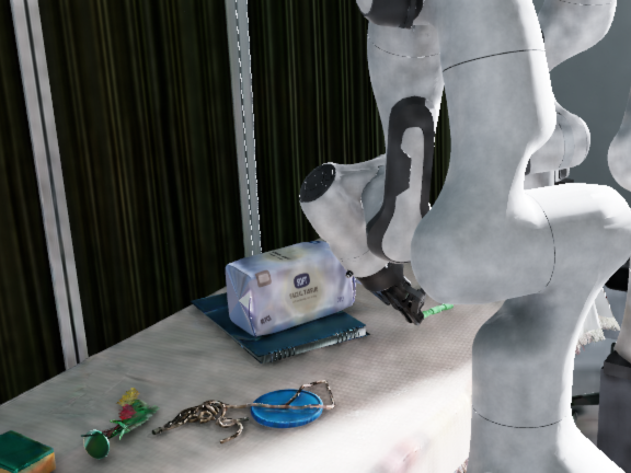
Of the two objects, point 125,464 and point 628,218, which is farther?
point 125,464

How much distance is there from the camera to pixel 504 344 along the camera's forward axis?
1022mm

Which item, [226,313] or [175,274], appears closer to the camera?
[226,313]

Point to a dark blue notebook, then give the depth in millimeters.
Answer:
(275, 345), 1588 millimeters

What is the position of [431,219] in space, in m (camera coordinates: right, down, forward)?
(0.117, -0.017, 0.971)

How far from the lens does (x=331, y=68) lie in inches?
89.97

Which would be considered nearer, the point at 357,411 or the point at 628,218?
the point at 628,218

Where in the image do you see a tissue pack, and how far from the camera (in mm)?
(256, 284), 1589 mm

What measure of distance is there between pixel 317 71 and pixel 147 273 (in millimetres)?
634

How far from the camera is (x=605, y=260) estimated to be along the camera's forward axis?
1.000 m

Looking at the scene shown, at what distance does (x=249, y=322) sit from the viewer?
63.59 inches

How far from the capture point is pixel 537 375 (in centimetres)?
100.9

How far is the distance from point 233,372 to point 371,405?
0.820 feet

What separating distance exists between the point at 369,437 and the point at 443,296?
1.365 ft

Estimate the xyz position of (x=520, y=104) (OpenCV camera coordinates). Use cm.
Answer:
(20.8, -13.4, 96.6)

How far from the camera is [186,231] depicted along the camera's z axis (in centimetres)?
208.8

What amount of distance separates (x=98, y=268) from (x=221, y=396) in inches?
22.59

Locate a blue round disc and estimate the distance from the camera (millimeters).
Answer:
[291, 417], 1370 millimeters

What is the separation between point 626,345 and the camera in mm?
1470

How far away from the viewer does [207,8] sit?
2026mm
